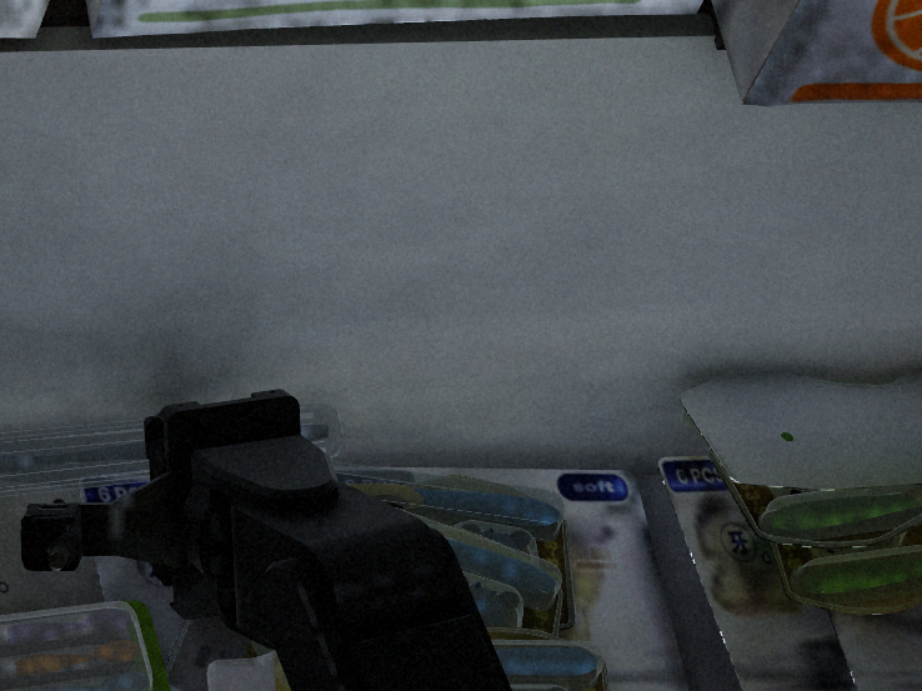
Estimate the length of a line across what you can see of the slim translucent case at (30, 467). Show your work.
Actual size ≈ 3.1 cm
Edges: (26, 430), (33, 493)
Size in pixels = sqrt((33 - 26)^2 + (493 - 430)^2) = 63 px
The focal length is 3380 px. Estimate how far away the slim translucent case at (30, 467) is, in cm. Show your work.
Depth = focal length * actual size / size in pixels = 3380 * 3.1 / 63 = 166.3 cm
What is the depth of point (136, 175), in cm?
146.4
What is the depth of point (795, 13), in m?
1.358
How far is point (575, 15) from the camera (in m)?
1.418
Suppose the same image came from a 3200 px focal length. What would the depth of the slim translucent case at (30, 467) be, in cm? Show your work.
Depth = focal length * actual size / size in pixels = 3200 * 3.1 / 63 = 157.5 cm
